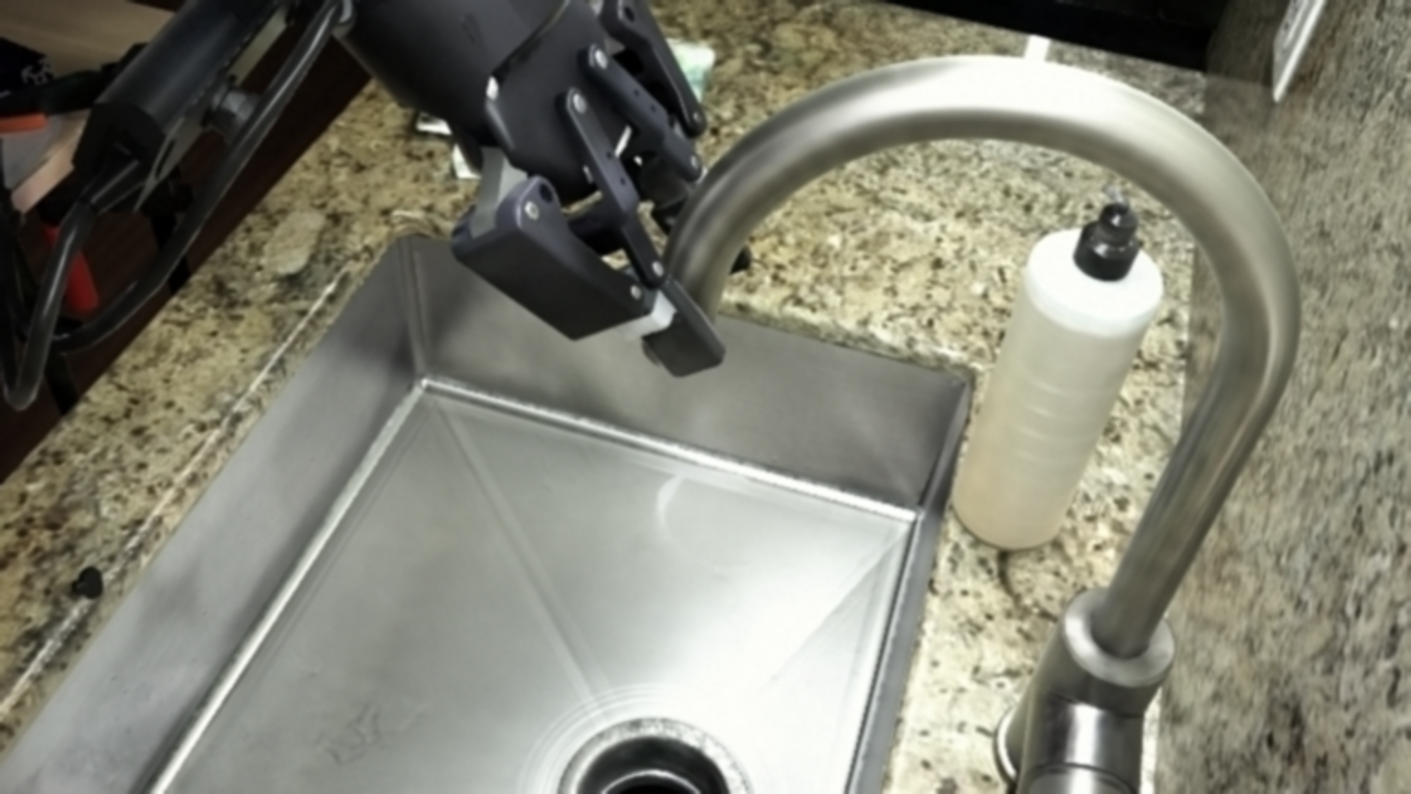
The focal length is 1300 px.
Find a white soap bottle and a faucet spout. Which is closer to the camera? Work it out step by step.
White soap bottle: pixel (1084, 317), depth ≈ 57.3 cm
Faucet spout: pixel (733, 212), depth ≈ 40.4 cm
Comparison: 40.4 < 57.3
Answer: faucet spout
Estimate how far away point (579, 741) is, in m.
0.784
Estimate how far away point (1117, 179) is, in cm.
93.8
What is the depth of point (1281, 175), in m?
0.687
